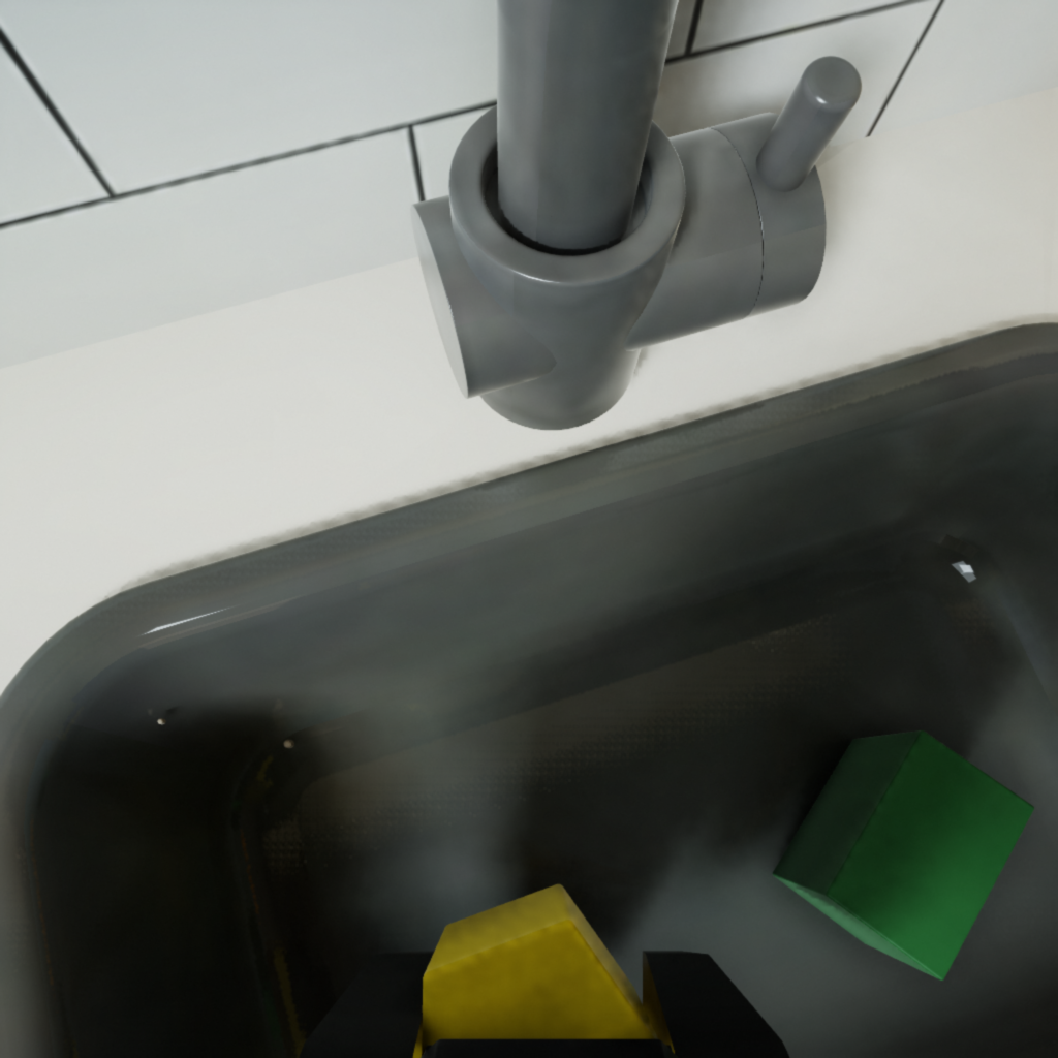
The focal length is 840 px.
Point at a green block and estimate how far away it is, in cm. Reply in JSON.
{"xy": [875, 850], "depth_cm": 16.4}
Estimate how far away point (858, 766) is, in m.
0.191
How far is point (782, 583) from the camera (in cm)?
21.4
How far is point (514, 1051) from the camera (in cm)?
9.0
